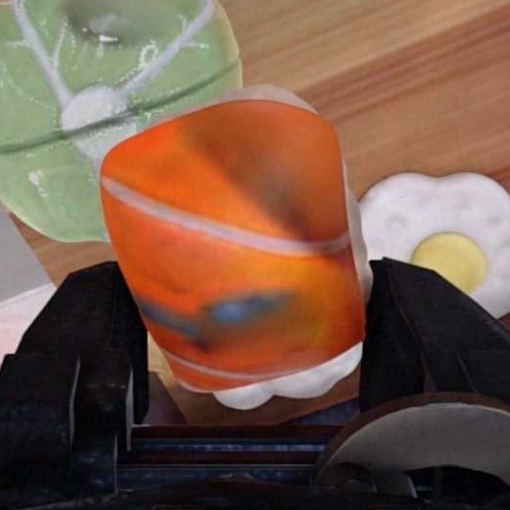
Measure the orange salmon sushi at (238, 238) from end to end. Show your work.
Real size ~ 3.5 cm
Endpoints: (123, 274), (356, 203)
Size in the image = sqrt((356 - 123)**2 + (274 - 203)**2) = 244 px
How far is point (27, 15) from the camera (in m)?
0.221
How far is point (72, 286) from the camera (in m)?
0.165
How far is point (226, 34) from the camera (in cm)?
23.8
